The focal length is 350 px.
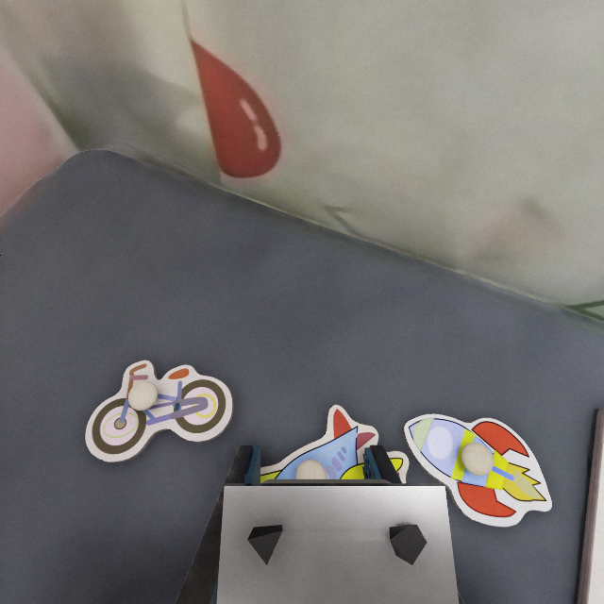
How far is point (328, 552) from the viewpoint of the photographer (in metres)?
0.041

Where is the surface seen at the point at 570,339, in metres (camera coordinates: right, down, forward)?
(0.146, 0.020, 0.191)

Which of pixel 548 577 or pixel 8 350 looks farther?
pixel 8 350

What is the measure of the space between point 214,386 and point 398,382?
3.69 inches

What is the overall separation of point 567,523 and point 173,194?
27.5 cm

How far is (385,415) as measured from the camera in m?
0.174

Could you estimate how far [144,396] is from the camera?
0.165 metres

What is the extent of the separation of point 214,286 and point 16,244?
5.07 inches

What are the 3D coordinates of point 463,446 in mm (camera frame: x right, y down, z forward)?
(73, 66, 159)

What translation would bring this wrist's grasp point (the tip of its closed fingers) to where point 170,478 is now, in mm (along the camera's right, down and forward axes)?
(-65, 10, 10)

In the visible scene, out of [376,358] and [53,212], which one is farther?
[53,212]

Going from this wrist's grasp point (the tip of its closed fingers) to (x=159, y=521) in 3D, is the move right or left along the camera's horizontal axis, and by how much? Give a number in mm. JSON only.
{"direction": "left", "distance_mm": 67}

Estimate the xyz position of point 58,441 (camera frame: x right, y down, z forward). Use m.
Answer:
(-0.117, 0.067, 0.169)

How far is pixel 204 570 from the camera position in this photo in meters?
0.088

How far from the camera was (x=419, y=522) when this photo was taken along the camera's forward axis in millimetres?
42

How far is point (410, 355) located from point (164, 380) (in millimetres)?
128

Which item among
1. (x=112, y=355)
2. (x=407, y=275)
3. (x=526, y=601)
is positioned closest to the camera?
(x=526, y=601)

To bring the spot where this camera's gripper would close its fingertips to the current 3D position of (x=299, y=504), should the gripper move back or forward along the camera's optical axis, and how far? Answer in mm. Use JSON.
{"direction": "back", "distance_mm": 109}

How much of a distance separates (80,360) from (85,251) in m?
0.070

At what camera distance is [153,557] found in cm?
14.9

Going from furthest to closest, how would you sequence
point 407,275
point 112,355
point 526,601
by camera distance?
point 407,275, point 112,355, point 526,601

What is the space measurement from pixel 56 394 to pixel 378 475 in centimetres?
16.1

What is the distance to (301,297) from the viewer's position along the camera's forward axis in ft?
0.661

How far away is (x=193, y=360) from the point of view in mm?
186

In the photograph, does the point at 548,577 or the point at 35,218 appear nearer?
the point at 548,577

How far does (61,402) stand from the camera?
177mm

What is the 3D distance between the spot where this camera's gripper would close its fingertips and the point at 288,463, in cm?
1.5
